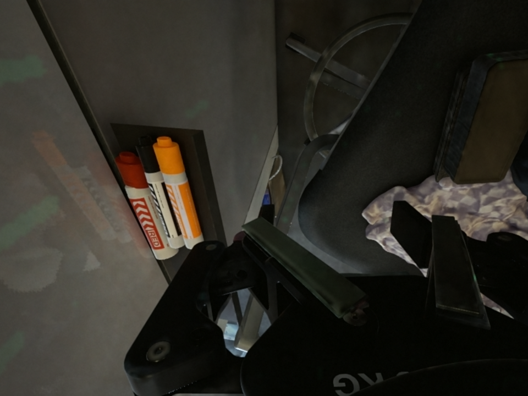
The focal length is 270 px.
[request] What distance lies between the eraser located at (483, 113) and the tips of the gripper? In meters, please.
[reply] approximately 0.190 meters
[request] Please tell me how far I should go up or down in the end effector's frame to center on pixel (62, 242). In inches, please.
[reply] down by 1.0 inches
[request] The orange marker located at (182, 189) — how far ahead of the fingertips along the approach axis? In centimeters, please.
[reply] approximately 5.9 centimeters
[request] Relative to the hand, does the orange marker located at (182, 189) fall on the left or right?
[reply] left
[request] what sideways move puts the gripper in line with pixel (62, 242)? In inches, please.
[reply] left by 7.1 inches
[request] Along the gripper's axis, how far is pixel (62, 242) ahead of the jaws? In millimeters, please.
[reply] approximately 5 millimeters
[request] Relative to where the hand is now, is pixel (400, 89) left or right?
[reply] right
